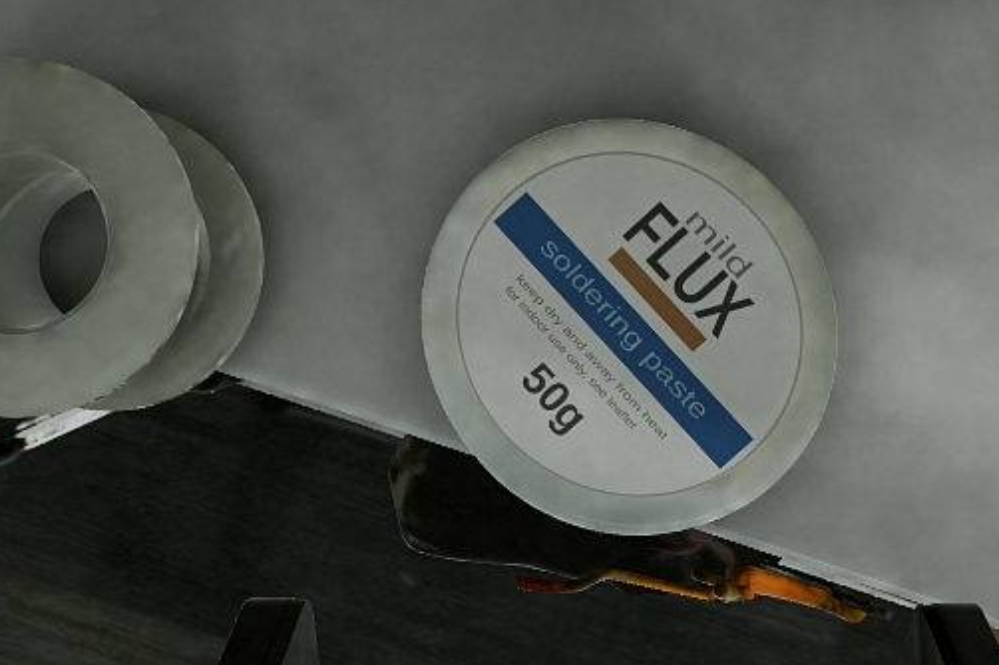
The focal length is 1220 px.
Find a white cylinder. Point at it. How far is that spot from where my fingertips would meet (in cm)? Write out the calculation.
Where the fingertips would meet: at (606, 608), depth: about 16.0 cm
White cylinder: at (582, 309), depth: about 17.9 cm
Forward = object depth - fingertip depth = 17.9 - 16.0 = 1.9 cm
Right of the fingertips: about -0.3 cm
Down from the fingertips: about -4.2 cm
Total distance = sqrt(forward^2 + right^2 + down^2) = sqrt(1.9^2 + (-0.3)^2 + (-4.2)^2) = 4.6 cm
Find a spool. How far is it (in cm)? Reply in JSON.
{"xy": [130, 156], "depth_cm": 17.7}
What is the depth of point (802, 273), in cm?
17.8
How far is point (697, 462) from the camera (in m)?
0.18
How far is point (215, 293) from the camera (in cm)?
20.7
